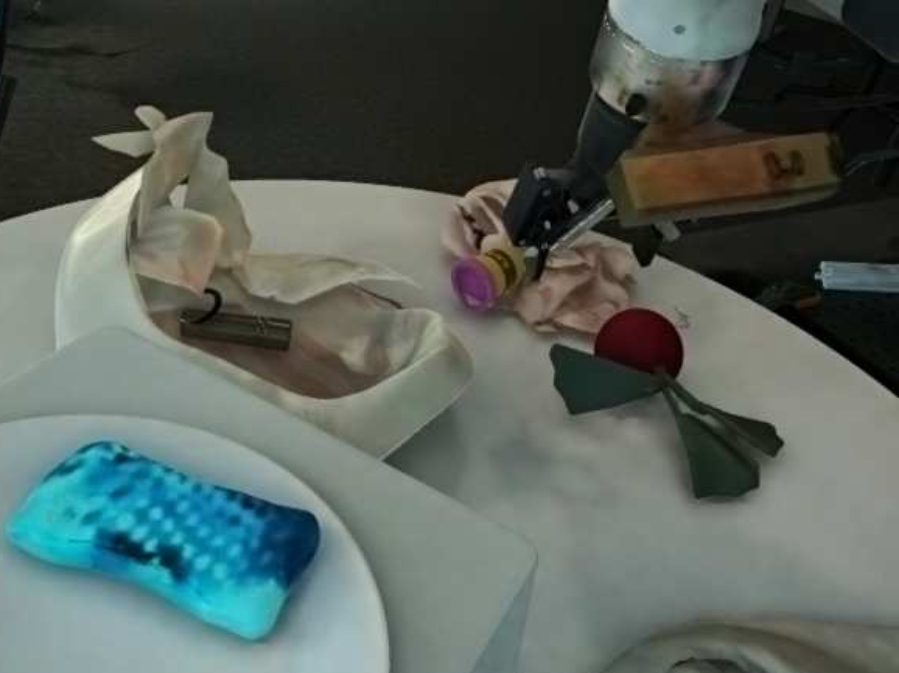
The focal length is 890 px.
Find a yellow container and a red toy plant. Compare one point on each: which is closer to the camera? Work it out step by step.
Yellow container: at (507, 260), depth ~ 82.1 cm
Red toy plant: at (633, 342), depth ~ 72.3 cm
Compare the depths: 72.3 < 82.1
Answer: red toy plant
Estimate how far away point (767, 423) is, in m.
0.749
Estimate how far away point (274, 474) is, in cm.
39.1
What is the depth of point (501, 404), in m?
0.732
